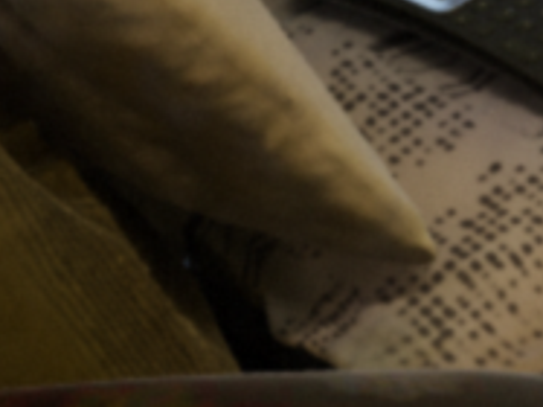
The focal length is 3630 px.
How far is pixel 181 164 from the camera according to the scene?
4.904 ft

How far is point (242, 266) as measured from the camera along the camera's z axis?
5.239 ft

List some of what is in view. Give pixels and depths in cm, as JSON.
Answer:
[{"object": "black remote control", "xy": [527, 50], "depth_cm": 157.6}]

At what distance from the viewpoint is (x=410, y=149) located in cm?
157.8

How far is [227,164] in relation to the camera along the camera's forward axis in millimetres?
1481

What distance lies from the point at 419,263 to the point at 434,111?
104 mm

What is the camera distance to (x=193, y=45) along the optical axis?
4.635 feet

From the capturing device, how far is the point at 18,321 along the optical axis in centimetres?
136.7

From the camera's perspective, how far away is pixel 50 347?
137.8 cm

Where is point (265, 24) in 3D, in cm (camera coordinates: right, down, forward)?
(-0.2, -7.2, 145.5)

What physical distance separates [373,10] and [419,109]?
62mm

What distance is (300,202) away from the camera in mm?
1483

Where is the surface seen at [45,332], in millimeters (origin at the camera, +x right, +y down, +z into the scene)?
(-86, 49, 1377)

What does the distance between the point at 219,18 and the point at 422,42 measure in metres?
0.234
